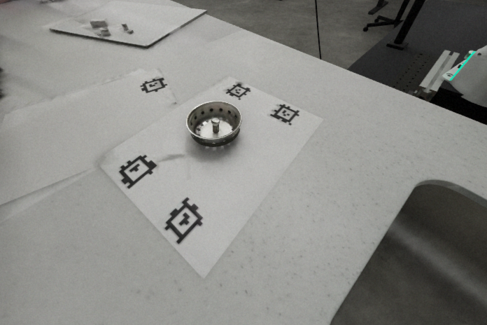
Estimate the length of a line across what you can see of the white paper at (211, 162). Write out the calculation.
Real size ~ 27.3 cm
Opposite edges: (149, 220), (280, 99)
Size in the image = sqrt((280 - 149)**2 + (220 - 99)**2) = 178 px
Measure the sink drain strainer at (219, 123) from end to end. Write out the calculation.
Real size ~ 7.8 cm
Opposite edges: (186, 123), (241, 123)
Size in the image = 241 - 186 = 55 px
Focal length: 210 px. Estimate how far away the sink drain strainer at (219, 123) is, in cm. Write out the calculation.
Depth = focal length * real size / size in the image = 210 * 7.8 / 55 = 29.8 cm
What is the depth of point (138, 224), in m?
0.24
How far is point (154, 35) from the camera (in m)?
0.59
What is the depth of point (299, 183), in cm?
26.5
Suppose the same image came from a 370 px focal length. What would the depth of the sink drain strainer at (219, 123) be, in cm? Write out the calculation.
Depth = focal length * real size / size in the image = 370 * 7.8 / 55 = 52.5 cm
